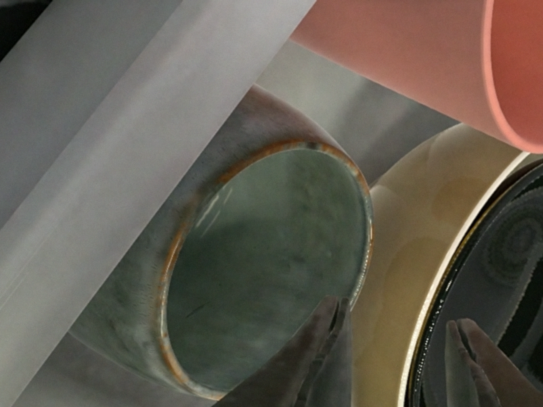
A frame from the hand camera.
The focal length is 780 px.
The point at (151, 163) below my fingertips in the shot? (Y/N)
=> N.
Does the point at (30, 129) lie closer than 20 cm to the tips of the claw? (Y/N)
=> Y
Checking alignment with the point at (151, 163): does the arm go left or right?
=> Should be left.
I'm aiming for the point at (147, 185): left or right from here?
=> Left!
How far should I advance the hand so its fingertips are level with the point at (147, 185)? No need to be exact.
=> Something like 0.01 m.
